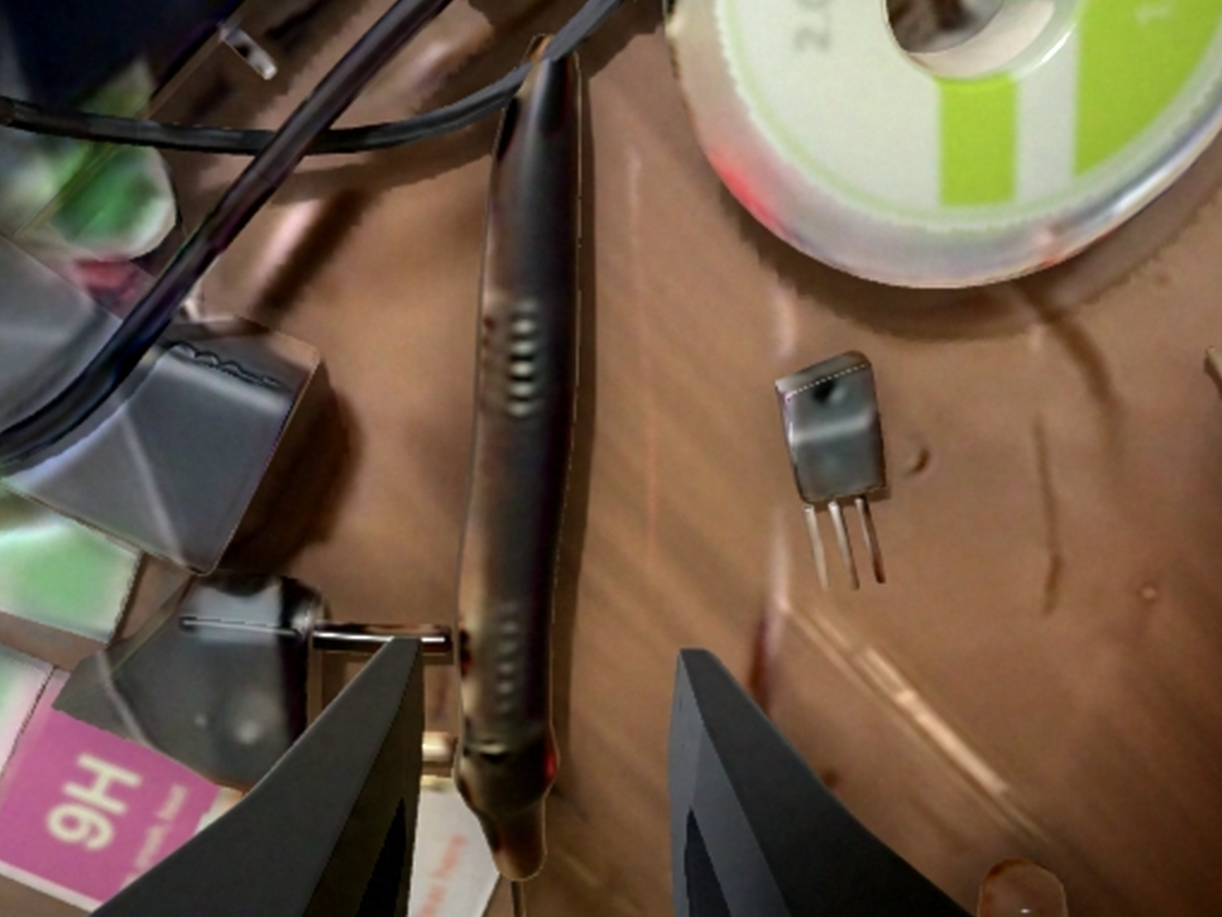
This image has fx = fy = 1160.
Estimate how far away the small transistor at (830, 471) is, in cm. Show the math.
True size ≈ 1.1 cm
Edge pixels: (792, 477), (885, 463)
Apparent size = sqrt((885 - 792)^2 + (477 - 463)^2) = 94 px
Distance = focal length * true size / apparent size = 1160 * 1.1 / 94 = 13.6 cm
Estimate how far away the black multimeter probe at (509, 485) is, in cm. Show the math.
True size ≈ 1.2 cm
Edge pixels: (466, 483), (568, 488)
Apparent size = sqrt((568 - 466)^2 + (488 - 483)^2) = 102 px
Distance = focal length * true size / apparent size = 1160 * 1.2 / 102 = 13.6 cm
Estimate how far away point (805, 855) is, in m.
0.07
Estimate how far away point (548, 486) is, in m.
0.14
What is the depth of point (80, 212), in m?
0.13
